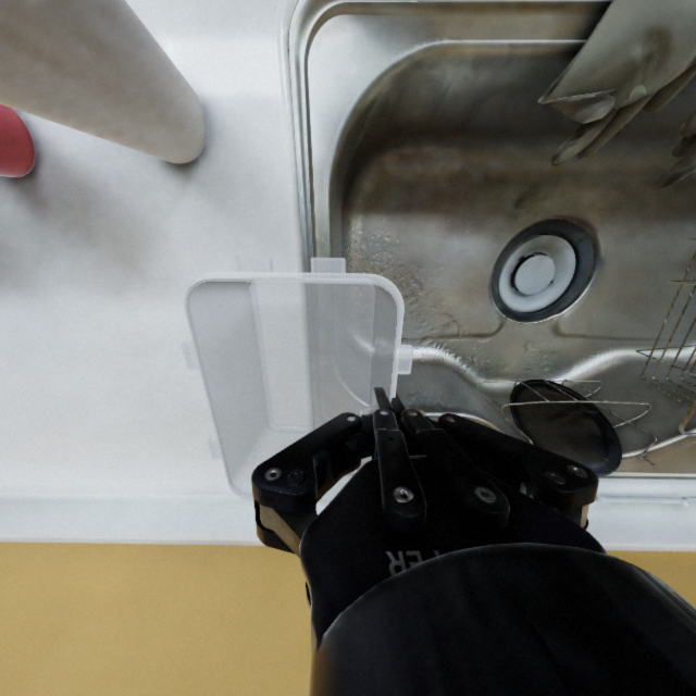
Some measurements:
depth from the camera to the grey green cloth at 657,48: 7 inches.
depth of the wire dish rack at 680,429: 13 inches.
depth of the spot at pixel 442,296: 17 inches.
